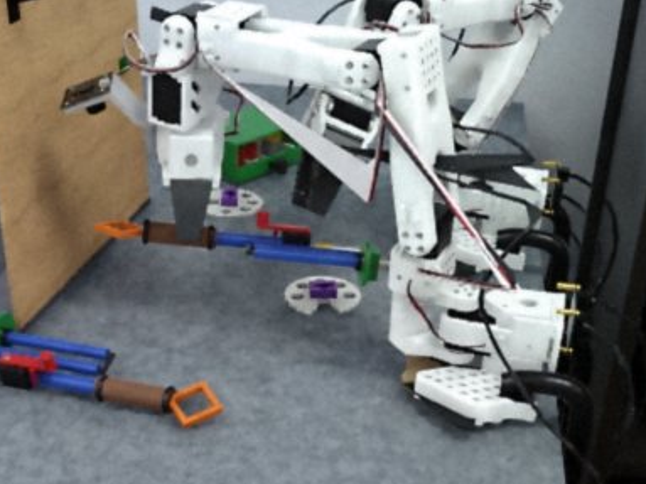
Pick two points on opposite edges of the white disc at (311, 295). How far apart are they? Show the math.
Real size ≈ 6.3 cm
Endpoints: (285, 295), (360, 295)
Apparent size = 360 - 285 = 75 px
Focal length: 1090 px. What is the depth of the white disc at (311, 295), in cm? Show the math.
Distance from the camera = focal length · real size / apparent size = 1090 · 6.3 / 75 = 91.6 cm
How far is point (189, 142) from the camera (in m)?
0.770
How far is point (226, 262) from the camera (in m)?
0.971
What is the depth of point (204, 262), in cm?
97.0
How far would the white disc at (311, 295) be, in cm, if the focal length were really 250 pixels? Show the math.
Distance from the camera = focal length · real size / apparent size = 250 · 6.3 / 75 = 21.0 cm
